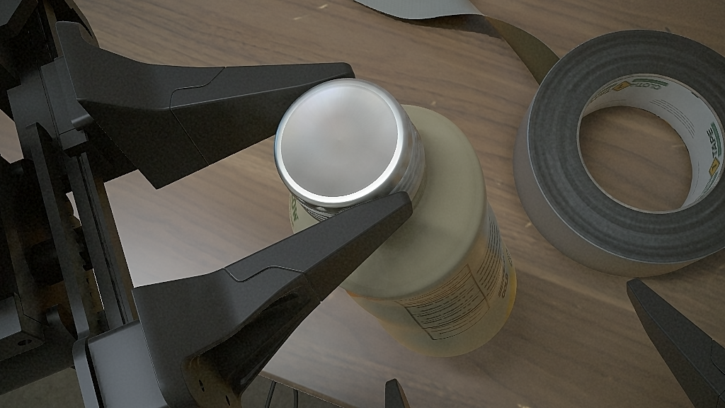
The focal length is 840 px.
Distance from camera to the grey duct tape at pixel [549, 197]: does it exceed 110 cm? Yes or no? No.
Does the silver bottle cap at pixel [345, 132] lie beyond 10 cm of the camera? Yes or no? Yes.
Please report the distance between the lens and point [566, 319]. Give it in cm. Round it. 48 cm.
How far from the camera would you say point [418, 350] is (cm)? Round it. 36 cm.
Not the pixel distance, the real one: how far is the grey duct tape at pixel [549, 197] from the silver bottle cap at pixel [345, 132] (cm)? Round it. 25 cm.
